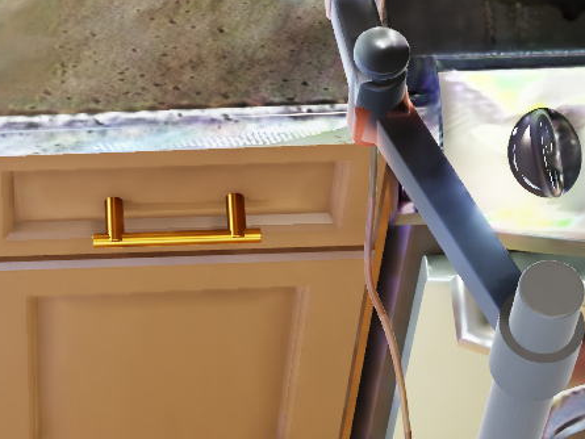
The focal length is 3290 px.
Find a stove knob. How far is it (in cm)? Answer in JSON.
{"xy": [537, 145], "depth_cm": 202.6}
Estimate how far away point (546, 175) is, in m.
2.02
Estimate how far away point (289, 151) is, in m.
2.10
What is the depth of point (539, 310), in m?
1.55
